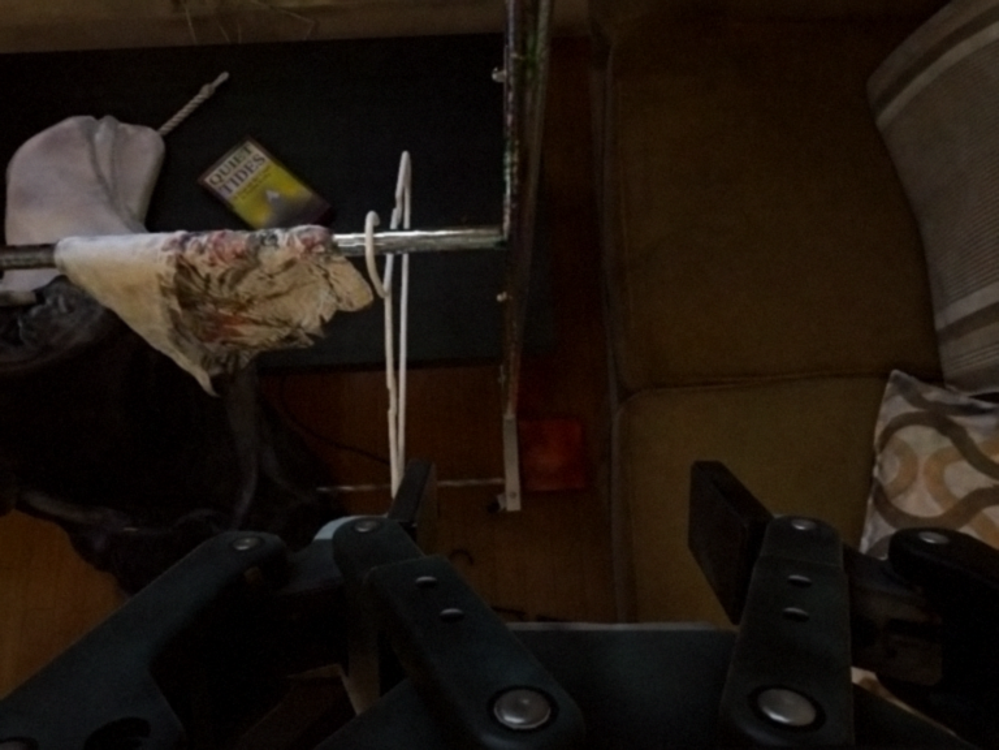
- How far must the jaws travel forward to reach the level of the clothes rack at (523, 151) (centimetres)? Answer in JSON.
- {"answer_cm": 32.2}
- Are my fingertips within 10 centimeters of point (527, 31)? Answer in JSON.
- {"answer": false}
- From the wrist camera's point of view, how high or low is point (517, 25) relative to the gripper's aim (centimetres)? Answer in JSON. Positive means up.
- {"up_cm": 16.7}
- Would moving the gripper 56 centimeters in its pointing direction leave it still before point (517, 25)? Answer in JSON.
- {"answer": false}
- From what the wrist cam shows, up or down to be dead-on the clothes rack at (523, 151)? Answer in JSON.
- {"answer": "up"}
